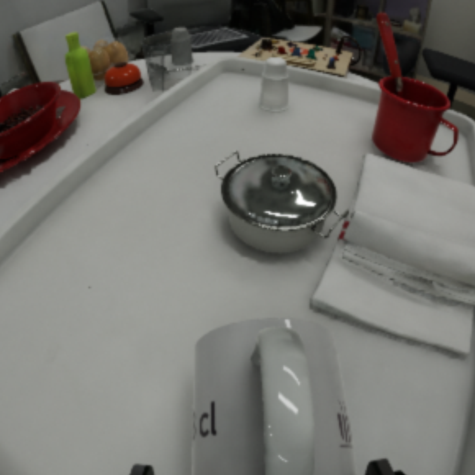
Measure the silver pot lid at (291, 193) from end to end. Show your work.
Actual size ≈ 9.4 cm
Edge pixels: (224, 193), (334, 193)
Apparent size = 334 − 224 = 110 px
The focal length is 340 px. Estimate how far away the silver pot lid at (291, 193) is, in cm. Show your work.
Distance = focal length × actual size / apparent size = 340 × 9.4 / 110 = 29.1 cm
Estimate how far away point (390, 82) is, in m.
0.381
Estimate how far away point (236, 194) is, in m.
0.280
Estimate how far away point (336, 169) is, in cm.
37.0
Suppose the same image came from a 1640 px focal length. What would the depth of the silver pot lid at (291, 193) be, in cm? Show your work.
Distance = focal length × actual size / apparent size = 1640 × 9.4 / 110 = 140.1 cm
